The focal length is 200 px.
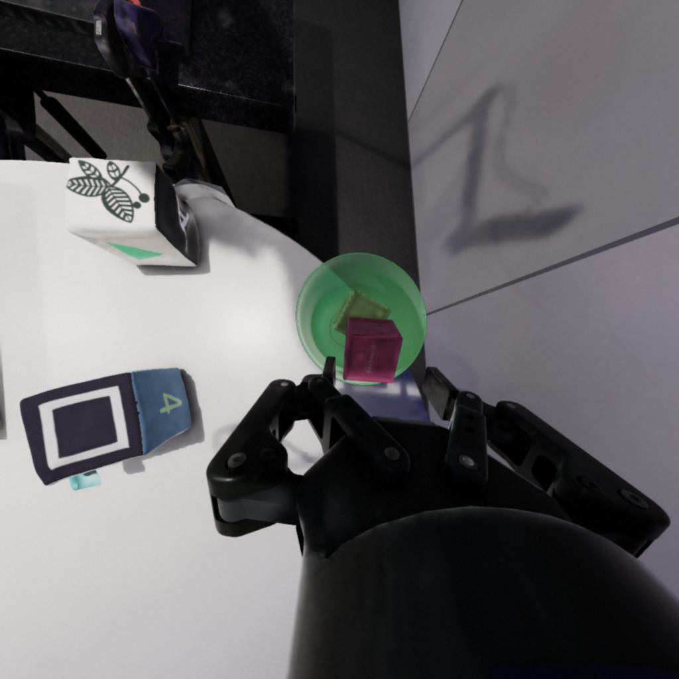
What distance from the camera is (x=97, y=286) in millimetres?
256

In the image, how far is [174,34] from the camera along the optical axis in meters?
0.26

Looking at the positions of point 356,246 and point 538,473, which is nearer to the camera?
point 538,473

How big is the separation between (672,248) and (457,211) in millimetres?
653

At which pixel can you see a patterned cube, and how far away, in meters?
[114, 204], 0.197 meters

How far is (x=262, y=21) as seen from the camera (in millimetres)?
303

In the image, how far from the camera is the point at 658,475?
39.5 cm

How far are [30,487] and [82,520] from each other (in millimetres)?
66

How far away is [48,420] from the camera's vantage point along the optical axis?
0.556 feet

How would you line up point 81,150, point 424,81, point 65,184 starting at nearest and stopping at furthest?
point 65,184 < point 81,150 < point 424,81

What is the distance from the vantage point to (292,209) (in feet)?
3.59

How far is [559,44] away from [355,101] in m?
1.09

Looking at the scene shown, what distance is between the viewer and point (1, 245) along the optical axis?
0.24 meters

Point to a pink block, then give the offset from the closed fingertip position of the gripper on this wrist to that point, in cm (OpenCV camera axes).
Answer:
(384, 347), offset (1.3, -1.6, 3.3)

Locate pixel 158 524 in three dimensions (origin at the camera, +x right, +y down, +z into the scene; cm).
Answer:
(-21.5, 22.0, 24.2)

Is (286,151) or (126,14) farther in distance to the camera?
(286,151)

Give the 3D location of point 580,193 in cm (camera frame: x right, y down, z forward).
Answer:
(59.1, -35.7, 49.9)

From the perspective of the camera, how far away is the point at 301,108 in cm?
116.7

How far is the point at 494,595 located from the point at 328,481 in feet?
0.15
